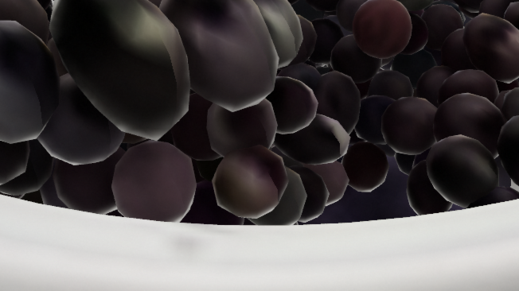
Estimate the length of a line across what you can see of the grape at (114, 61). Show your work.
True size ≈ 2.5 cm
Edges: (81, 91), (165, 16)
Size in pixels = √((165 - 81)² + (91 - 16)²) = 113 px
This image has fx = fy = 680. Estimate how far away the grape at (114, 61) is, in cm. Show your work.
Depth = focal length · true size / size in pixels = 680 · 2.5 / 113 = 15.0 cm
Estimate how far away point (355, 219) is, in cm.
33.2
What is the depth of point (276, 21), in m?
0.204
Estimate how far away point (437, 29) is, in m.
0.333
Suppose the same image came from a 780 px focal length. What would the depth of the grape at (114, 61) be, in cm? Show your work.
Depth = focal length · true size / size in pixels = 780 · 2.5 / 113 = 17.3 cm
